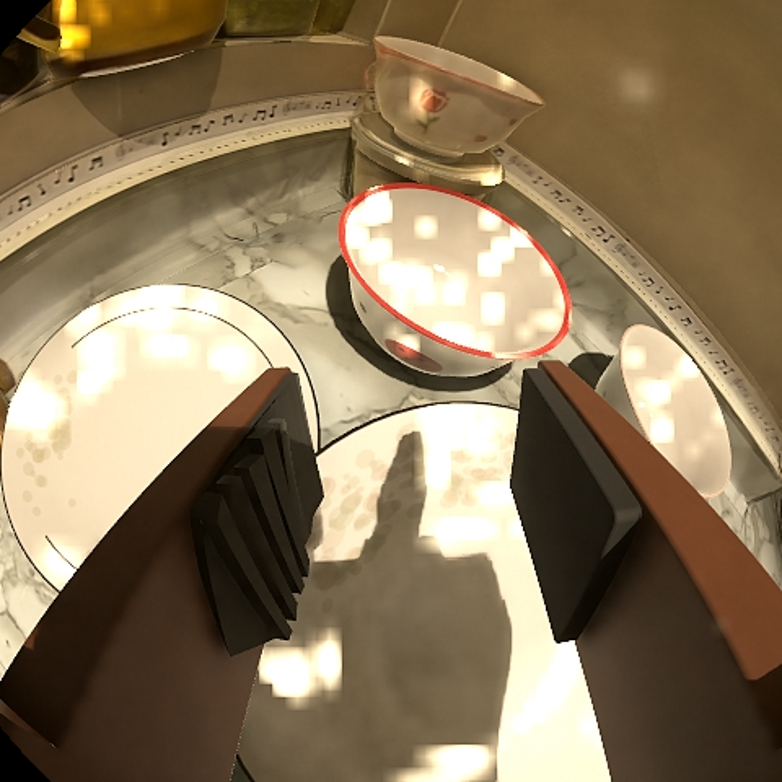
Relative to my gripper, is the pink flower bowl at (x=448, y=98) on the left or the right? Right, that's it.
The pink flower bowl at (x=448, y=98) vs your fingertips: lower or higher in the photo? In the photo, the pink flower bowl at (x=448, y=98) appears higher than the fingertips.
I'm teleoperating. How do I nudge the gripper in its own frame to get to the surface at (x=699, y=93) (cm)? The surface at (x=699, y=93) is 18.6 centimeters right, 15.4 centimeters up and 14.9 centimeters forward.
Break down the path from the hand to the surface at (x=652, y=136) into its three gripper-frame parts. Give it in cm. Shift 16.3 centimeters right, 11.9 centimeters up and 17.9 centimeters forward.
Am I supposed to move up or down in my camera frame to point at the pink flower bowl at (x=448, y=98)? Looks like up.
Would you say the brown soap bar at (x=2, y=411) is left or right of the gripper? Looks like left.
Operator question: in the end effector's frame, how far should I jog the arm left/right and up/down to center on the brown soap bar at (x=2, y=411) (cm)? To center the brown soap bar at (x=2, y=411) on the tool axis, the gripper moves 19.1 centimeters left and 1.2 centimeters down.
